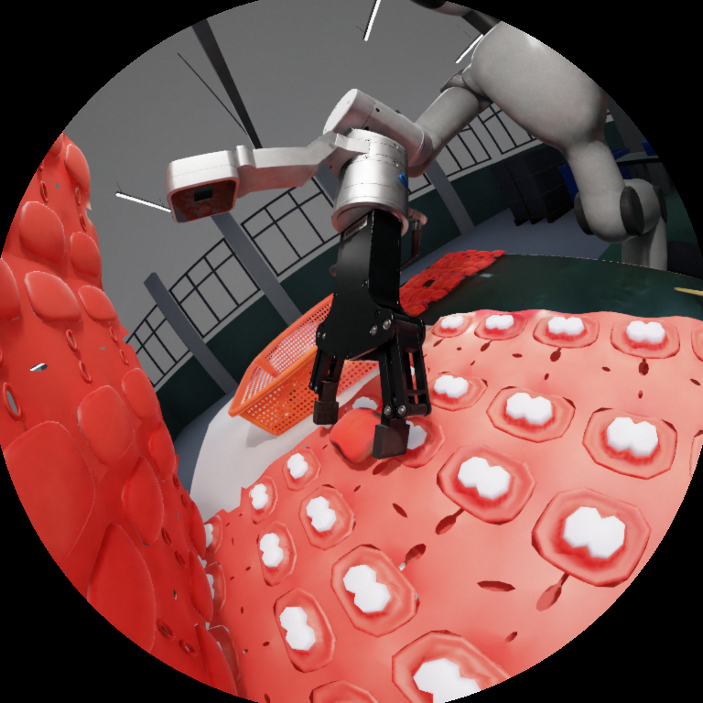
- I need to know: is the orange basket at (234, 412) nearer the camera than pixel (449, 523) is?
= No.
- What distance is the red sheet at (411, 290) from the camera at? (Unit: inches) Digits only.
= 26.9
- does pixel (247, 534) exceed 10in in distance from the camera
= No.
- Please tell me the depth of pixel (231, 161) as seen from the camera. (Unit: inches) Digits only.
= 3.9
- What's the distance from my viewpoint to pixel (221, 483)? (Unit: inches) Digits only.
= 14.1
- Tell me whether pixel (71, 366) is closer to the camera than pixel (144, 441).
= Yes.
